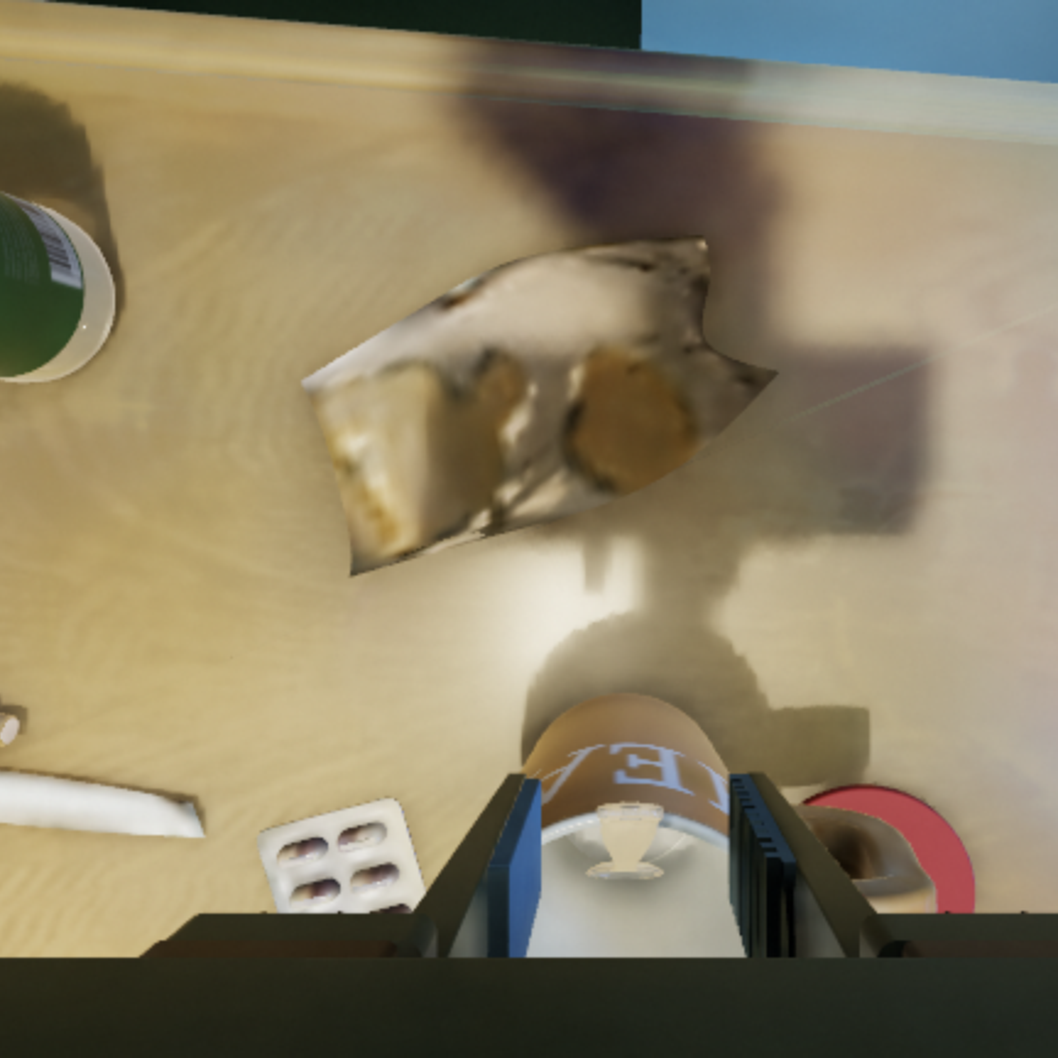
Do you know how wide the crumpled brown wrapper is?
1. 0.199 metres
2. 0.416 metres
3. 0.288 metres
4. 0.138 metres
4
